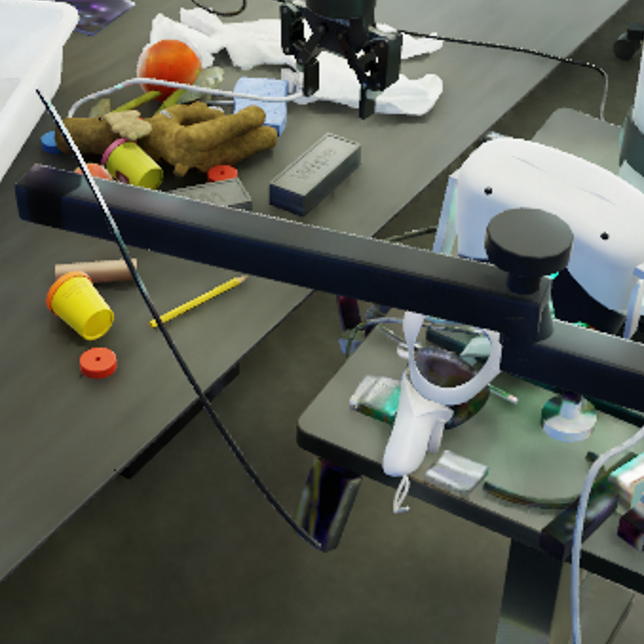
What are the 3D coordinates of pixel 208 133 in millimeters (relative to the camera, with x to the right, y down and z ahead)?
(-128, -211, 1561)

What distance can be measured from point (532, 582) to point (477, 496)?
44.3 cm

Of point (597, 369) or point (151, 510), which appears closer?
point (597, 369)

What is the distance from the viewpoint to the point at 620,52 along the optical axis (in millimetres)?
3296

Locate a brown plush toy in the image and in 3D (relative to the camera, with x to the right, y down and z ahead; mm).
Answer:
(171, 141), at (-168, -202, 1563)

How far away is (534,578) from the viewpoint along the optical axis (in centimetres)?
149.2

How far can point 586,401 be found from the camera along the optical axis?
1.154 meters

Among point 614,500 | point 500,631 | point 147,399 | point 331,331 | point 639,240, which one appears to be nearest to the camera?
point 639,240

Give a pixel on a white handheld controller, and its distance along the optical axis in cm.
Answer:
(424, 411), 110.4 cm

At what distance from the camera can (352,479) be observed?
1.140 metres

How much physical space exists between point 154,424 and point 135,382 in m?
0.060

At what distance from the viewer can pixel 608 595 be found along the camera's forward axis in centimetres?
192.1

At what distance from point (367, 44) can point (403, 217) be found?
53.07 inches

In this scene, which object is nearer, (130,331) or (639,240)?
(639,240)

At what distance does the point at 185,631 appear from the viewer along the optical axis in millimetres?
2011

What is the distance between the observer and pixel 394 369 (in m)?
1.198

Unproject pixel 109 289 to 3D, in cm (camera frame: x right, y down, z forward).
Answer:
(-21.7, -3.3, 143.1)

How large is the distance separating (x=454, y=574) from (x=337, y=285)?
1580 millimetres

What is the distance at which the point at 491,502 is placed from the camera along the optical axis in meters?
1.085
